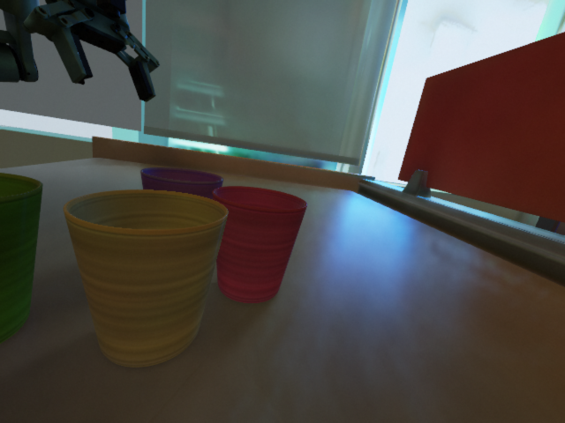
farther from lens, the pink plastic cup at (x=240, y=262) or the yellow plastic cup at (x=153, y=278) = pink plastic cup
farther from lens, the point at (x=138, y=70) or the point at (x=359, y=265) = point at (x=138, y=70)
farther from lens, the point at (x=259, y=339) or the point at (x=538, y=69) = point at (x=538, y=69)
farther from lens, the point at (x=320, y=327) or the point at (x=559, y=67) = point at (x=559, y=67)
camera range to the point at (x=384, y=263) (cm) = 31.9
